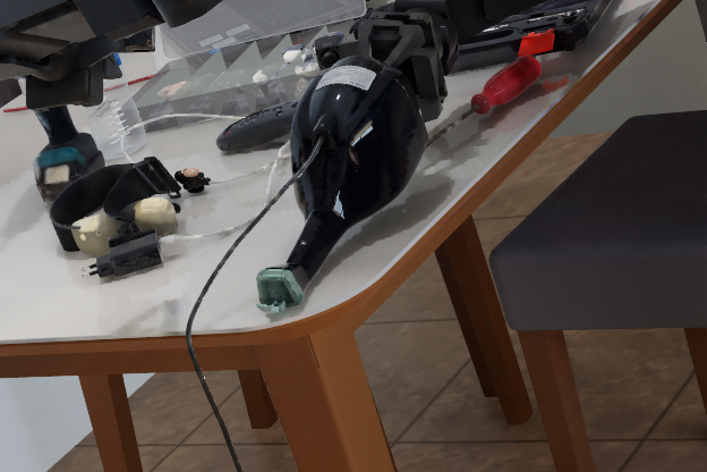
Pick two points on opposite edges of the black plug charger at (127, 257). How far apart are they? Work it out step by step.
Actual size ≈ 6.8 cm
Edge pixels: (96, 268), (160, 247)
Size in pixels = √((160 − 96)² + (268 − 247)²) = 67 px
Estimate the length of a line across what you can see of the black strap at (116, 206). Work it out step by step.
Actual size ≈ 14.8 cm
Edge pixels: (53, 225), (181, 188)
Size in pixels = √((181 − 53)² + (225 − 188)²) = 133 px
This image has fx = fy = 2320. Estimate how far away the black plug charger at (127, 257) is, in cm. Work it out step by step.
Distance from the camera = focal length × actual size / size in pixels = 2320 × 6.8 / 67 = 235.5 cm
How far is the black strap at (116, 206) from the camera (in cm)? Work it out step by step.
Distance from the camera = focal length × actual size / size in pixels = 2320 × 14.8 / 133 = 258.2 cm
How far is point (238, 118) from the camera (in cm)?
269.7
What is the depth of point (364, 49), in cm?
230.9
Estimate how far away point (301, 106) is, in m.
2.225
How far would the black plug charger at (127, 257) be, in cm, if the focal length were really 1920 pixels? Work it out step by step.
Distance from the camera = focal length × actual size / size in pixels = 1920 × 6.8 / 67 = 194.9 cm
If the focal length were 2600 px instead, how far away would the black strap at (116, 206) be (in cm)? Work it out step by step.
Distance from the camera = focal length × actual size / size in pixels = 2600 × 14.8 / 133 = 289.3 cm
